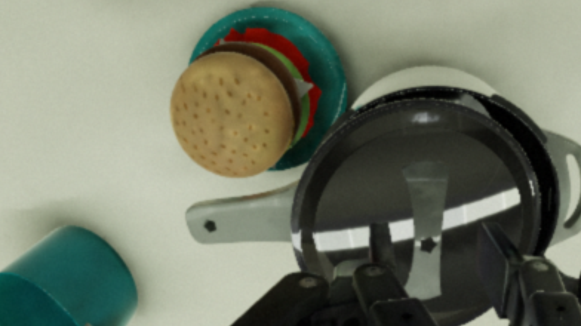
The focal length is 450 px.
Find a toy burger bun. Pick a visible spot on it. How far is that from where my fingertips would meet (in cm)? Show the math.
Where the fingertips would meet: at (431, 243), depth ≈ 17.1 cm
Toy burger bun: at (243, 138), depth ≈ 20.2 cm
Forward = object depth − fingertip depth = 20.2 − 17.1 = 3.1 cm
Right of the fingertips ≈ -8.1 cm
Down from the fingertips ≈ -4.5 cm
Straight-line distance = √(forward² + right² + down²) = √(3.1² + (-8.1)² + (-4.5)²) = 9.8 cm
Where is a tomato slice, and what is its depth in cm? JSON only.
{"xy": [291, 49], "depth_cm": 22.6}
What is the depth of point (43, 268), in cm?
26.6
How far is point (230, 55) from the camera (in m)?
0.197
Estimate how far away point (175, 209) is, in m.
0.307
